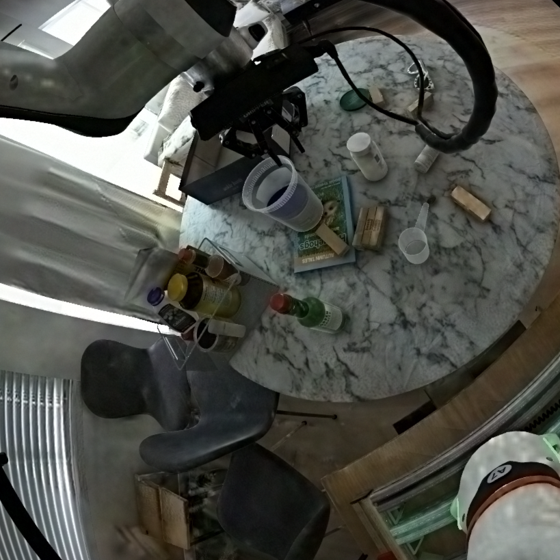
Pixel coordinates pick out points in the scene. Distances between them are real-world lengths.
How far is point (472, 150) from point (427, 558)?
73.4 centimetres

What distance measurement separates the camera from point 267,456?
78.3 cm

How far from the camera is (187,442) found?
2.653ft

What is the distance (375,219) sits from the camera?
1.544ft

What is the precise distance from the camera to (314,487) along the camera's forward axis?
674 mm

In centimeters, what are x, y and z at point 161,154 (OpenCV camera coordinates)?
(-75.3, -81.6, 156.6)

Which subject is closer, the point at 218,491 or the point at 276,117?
the point at 276,117

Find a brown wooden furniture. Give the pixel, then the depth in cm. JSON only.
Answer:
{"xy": [151, 500], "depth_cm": 119.9}

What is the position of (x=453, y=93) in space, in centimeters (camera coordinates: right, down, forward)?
(38.8, -41.0, 44.1)

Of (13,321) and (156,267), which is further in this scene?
(13,321)

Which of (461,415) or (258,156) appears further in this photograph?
(258,156)

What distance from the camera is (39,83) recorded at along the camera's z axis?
10.2 centimetres

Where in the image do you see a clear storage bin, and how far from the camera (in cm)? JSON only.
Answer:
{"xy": [239, 308], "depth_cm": 54.1}

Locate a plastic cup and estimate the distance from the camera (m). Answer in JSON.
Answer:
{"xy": [297, 213], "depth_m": 0.506}

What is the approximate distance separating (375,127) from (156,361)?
1363mm

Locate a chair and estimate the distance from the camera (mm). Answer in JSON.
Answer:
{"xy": [232, 394], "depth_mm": 993}

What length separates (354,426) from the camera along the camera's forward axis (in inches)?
43.12

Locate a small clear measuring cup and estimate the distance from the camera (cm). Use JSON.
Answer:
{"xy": [416, 236], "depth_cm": 42.8}

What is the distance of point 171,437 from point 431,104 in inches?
48.81

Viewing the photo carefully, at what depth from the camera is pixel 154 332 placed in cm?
164.8

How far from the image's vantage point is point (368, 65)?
598 millimetres

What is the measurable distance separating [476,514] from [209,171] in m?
0.99
